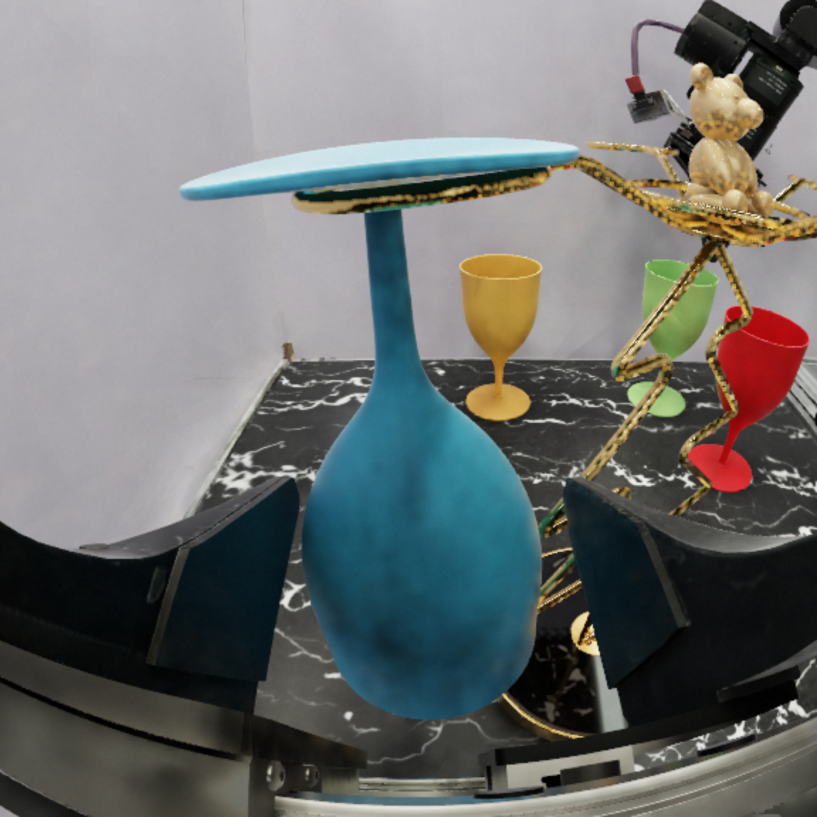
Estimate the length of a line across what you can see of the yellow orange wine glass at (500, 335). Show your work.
Physical span ≈ 18.5 cm
Opposite edges: (500, 254), (500, 421)
Apparent span = 421 − 254 = 167 px
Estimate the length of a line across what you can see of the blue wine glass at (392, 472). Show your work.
Physical span ≈ 5.4 cm
Opposite edges: (305, 510), (486, 433)
Apparent span = √((486 − 305)² + (510 − 433)²) = 197 px
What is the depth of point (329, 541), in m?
0.113
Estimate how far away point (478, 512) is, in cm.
11.1
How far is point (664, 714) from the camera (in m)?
0.082
